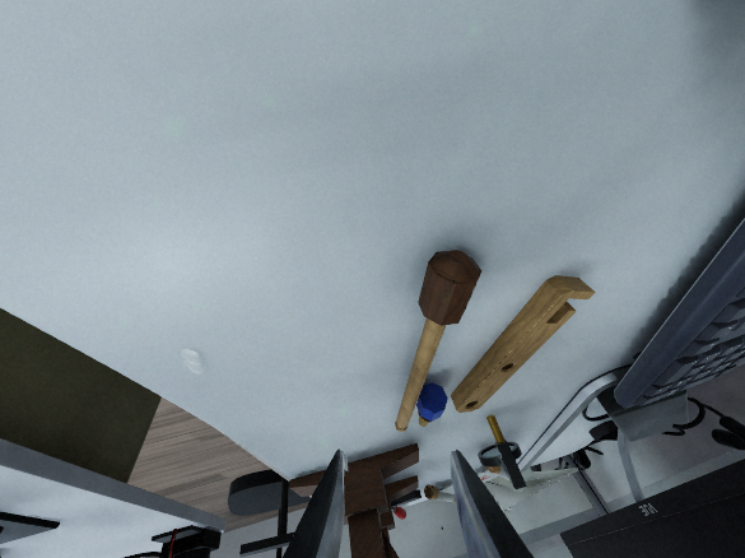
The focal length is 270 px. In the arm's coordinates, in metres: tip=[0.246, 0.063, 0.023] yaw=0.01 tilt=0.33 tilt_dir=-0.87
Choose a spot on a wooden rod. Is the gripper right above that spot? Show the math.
Wooden rod: at (455, 287)
Spot straight below the gripper: (370, 330)
Offset right in the image ≈ 0.029 m
Offset up in the image ≈ 0.046 m
Image right, in the arm's axes = (cos(yaw), sin(yaw)) = (cos(0.01), sin(0.01)) = (1.000, 0.010)
Image up, in the arm's axes = (-sin(yaw), cos(yaw)) = (-0.010, 1.000)
Move = offset right × image right + offset up × image up = 0.029 × (1.000, 0.010) + 0.046 × (-0.010, 1.000) = (0.029, 0.046) m
New position = tip + move = (0.246, 0.063) + (0.029, 0.046) = (0.275, 0.109) m
Length of the move = √(0.029² + 0.046²) = 0.054 m
Lined up (within 0.02 m)? 0.054 ≥ 0.02, so no
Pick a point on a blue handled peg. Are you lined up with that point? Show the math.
Blue handled peg: at (428, 408)
Spot straight below the gripper: (370, 330)
Offset right in the image ≈ 0.034 m
Offset up in the image ≈ -0.069 m
Image right, in the arm's axes = (cos(yaw), sin(yaw)) = (cos(0.01), sin(0.01)) = (1.000, 0.010)
Image up, in the arm's axes = (-sin(yaw), cos(yaw)) = (-0.010, 1.000)
Move = offset right × image right + offset up × image up = 0.034 × (1.000, 0.010) + (-0.069) × (-0.010, 1.000) = (0.035, -0.069) m
New position = tip + move = (0.246, 0.063) + (0.035, -0.069) = (0.281, -0.006) m
Length of the move = √(0.035² + (-0.069)²) = 0.077 m
Lined up (within 0.02 m)? 0.077 ≥ 0.02, so no
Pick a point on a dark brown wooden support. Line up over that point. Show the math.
Dark brown wooden support: at (378, 545)
Spot straight below the gripper: (370, 330)
Offset right in the image ≈ -0.007 m (as if seen from straight overhead; perspective puts the point's pixel right of the landing spot)
Offset up in the image ≈ -0.200 m
Image right, in the arm's axes = (cos(yaw), sin(yaw)) = (cos(0.01), sin(0.01)) = (1.000, 0.010)
Image up, in the arm's axes = (-sin(yaw), cos(yaw)) = (-0.010, 1.000)
Move = offset right × image right + offset up × image up = -0.007 × (1.000, 0.010) + (-0.200) × (-0.010, 1.000) = (-0.005, -0.200) m
New position = tip + move = (0.246, 0.063) + (-0.005, -0.200) = (0.241, -0.137) m
Length of the move = √((-0.005)² + (-0.200)²) = 0.200 m
Lined up already (within 0.02 m)? 0.200 ≥ 0.02, so no
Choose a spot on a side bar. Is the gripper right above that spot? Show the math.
Side bar: at (488, 371)
Spot straight below the gripper: (370, 330)
Offset right in the image ≈ 0.077 m
Offset up in the image ≈ -0.052 m
Image right, in the arm's axes = (cos(yaw), sin(yaw)) = (cos(0.01), sin(0.01)) = (1.000, 0.010)
Image up, in the arm's axes = (-sin(yaw), cos(yaw)) = (-0.010, 1.000)
Move = offset right × image right + offset up × image up = 0.077 × (1.000, 0.010) + (-0.052) × (-0.010, 1.000) = (0.078, -0.051) m
New position = tip + move = (0.246, 0.063) + (0.078, -0.051) = (0.324, 0.012) m
Length of the move = √(0.078² + (-0.051)²) = 0.093 m
Lined up (within 0.02 m)? 0.093 ≥ 0.02, so no
